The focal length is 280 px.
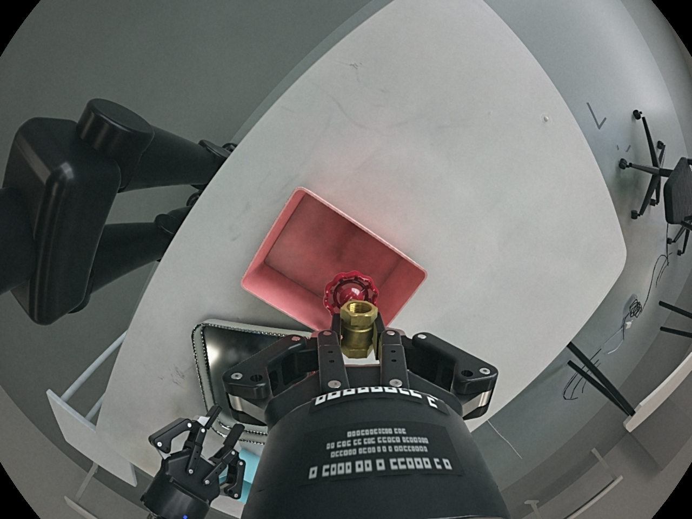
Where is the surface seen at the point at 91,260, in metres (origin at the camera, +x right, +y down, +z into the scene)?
(-0.369, 0.001, 0.280)

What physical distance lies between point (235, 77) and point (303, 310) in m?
1.021

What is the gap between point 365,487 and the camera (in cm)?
4.0

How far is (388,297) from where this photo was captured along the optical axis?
28.1cm

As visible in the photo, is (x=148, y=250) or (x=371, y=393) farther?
(x=148, y=250)

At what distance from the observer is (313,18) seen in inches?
30.92

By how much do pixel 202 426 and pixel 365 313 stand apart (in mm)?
263

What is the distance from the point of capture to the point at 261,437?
0.374m

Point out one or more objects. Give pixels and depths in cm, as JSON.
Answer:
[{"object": "black chair", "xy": [621, 165], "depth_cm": 97.8}, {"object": "brass valve", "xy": [354, 310], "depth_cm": 19.8}, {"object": "grey furniture", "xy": [110, 463], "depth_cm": 49.9}]

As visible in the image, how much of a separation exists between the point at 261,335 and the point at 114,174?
0.924ft

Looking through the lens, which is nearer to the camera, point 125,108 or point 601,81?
point 125,108

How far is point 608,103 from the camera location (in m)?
0.898

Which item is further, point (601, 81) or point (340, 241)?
point (601, 81)

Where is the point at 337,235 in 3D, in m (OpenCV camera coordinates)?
(-0.009, -0.025, 0.291)

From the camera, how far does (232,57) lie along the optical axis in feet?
2.672

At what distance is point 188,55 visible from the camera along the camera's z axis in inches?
30.96

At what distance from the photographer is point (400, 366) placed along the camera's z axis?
11.7 centimetres

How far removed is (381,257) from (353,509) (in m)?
0.273
